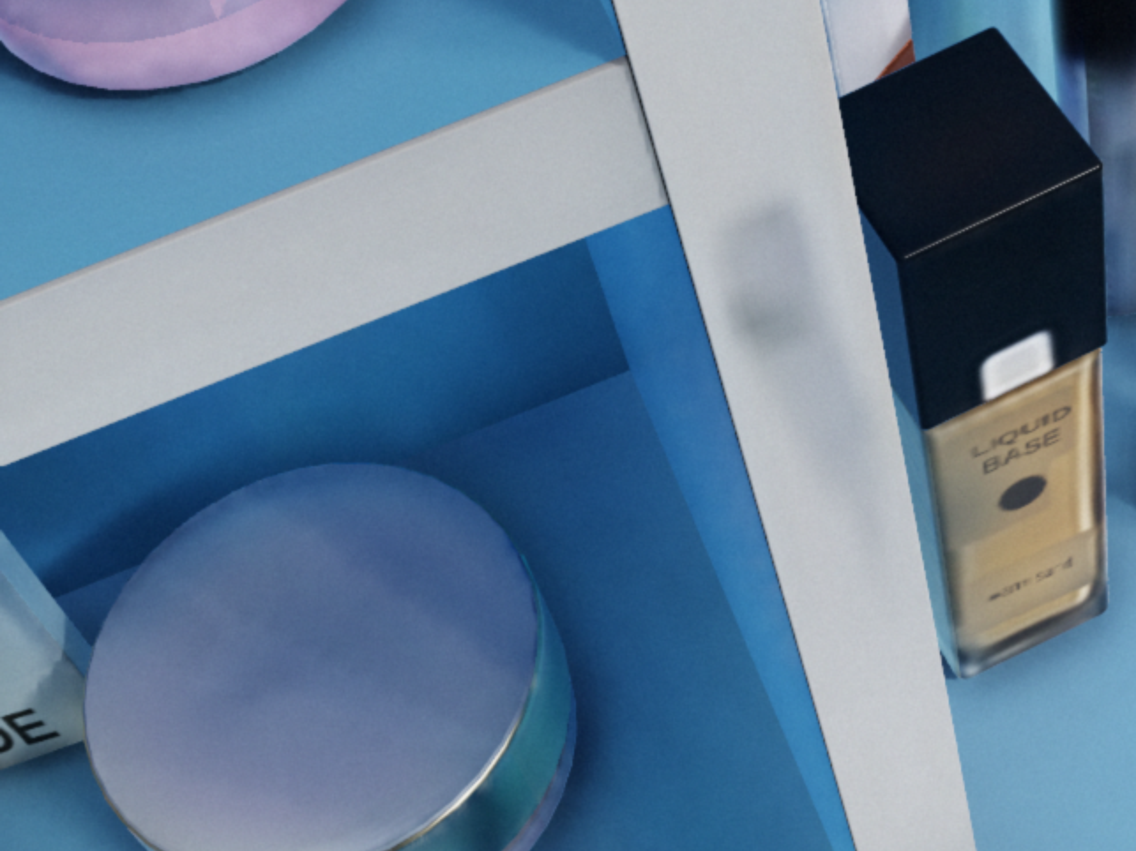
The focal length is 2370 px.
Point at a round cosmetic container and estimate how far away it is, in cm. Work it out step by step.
Pixel: (363, 710)
Opposite edges: (139, 841), (522, 554)
Size in pixels = sqrt((522 - 139)^2 + (841 - 554)^2) = 479 px
Real size ≈ 7.1 cm
Distance = focal length * real size / size in pixels = 2370 * 7.1 / 479 = 35.1 cm
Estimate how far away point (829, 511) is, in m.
0.231
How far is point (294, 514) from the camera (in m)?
0.371
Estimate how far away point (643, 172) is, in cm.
18.6
